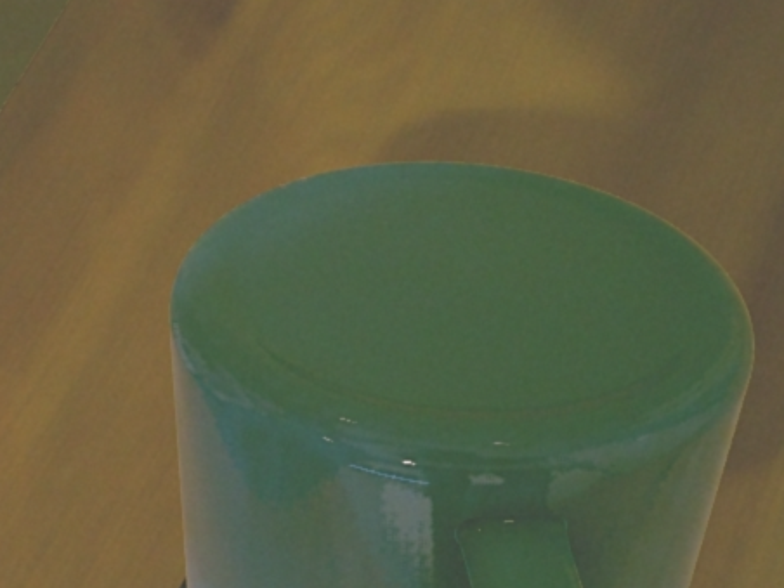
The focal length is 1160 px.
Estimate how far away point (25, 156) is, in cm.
29.1
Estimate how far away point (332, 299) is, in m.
0.158
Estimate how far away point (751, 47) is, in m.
0.293
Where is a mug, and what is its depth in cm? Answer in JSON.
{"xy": [545, 361], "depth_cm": 14.6}
